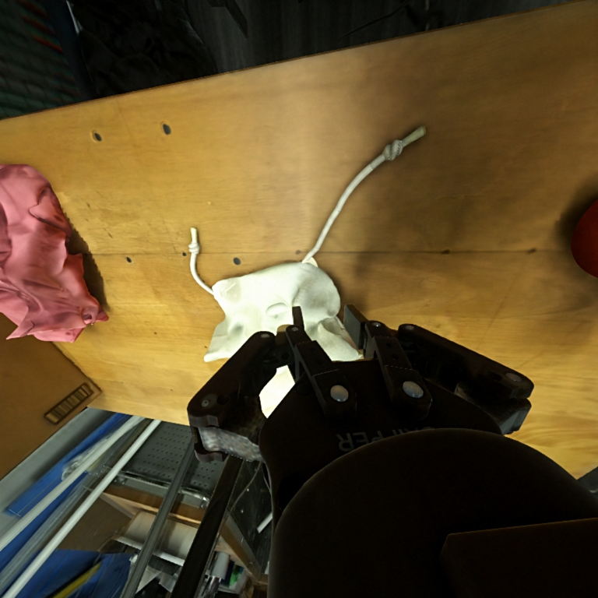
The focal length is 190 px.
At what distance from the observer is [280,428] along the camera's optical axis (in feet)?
0.212

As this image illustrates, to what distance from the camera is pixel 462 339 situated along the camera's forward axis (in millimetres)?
230

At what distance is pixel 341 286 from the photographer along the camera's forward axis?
8.85 inches

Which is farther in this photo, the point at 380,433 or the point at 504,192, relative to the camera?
the point at 504,192

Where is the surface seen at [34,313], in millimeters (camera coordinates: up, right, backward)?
(-19, -346, -254)

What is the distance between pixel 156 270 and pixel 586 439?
0.642m

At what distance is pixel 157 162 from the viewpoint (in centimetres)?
19.4

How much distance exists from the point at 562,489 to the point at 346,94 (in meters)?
0.216

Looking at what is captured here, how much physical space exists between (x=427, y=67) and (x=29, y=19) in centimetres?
131.4

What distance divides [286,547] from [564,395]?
401 millimetres

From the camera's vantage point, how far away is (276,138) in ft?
0.546

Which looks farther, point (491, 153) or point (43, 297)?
point (43, 297)

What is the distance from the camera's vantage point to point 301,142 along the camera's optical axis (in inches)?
6.48

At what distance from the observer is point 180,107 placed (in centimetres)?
16.8

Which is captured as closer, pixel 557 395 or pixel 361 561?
pixel 361 561

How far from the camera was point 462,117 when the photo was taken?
0.460ft

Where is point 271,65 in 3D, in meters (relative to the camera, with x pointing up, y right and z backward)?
(0.174, -0.021, -0.145)
